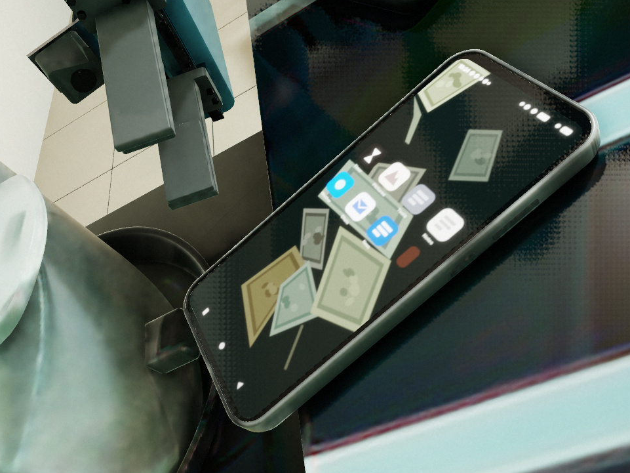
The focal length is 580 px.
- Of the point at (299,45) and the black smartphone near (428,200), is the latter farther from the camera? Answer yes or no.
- No
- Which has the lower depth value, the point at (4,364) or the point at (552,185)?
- The point at (552,185)
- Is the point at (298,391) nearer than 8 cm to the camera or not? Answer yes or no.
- No
